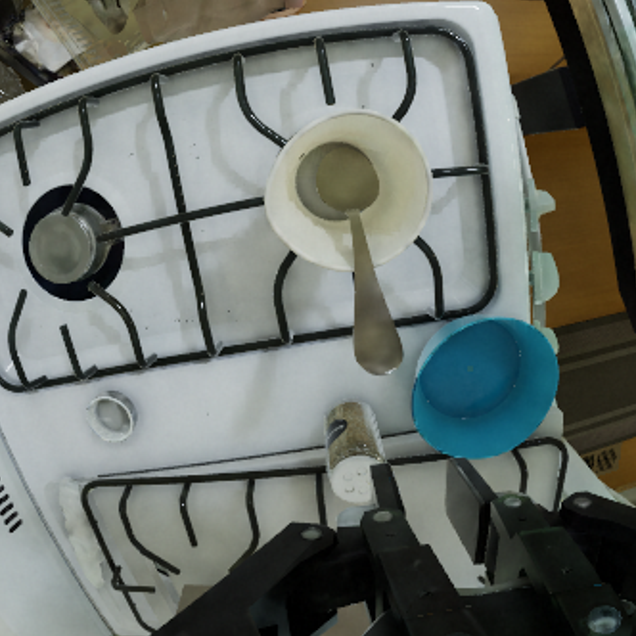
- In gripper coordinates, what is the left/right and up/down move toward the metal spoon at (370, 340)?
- It's 10 mm left and 42 mm up in the gripper's frame.
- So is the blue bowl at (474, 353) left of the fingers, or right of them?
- Right for the blue bowl.
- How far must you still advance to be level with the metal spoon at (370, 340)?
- Something like 70 mm.
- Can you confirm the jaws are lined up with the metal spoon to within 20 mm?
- no
